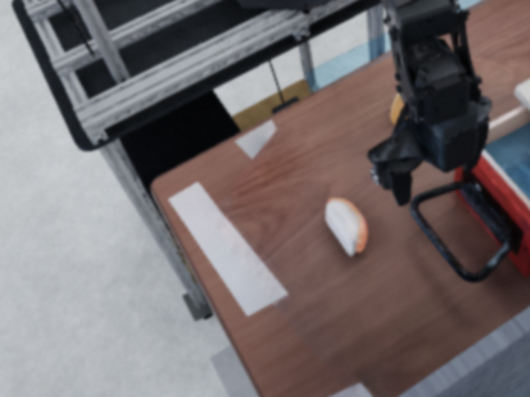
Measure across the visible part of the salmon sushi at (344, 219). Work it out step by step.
Physical span: about 5.6 cm
Opposite edges: (330, 198), (363, 247)
Apparent span = sqrt((363 - 330)^2 + (247 - 198)^2) = 59 px
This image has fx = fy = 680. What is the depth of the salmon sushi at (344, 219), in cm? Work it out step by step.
Distance from the camera = focal length * physical span / apparent span = 680 * 5.6 / 59 = 64.5 cm
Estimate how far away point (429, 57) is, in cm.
43.0
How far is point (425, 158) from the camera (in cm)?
47.7
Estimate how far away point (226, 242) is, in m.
0.674
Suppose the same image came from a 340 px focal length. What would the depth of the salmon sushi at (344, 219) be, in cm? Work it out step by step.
Distance from the camera = focal length * physical span / apparent span = 340 * 5.6 / 59 = 32.3 cm
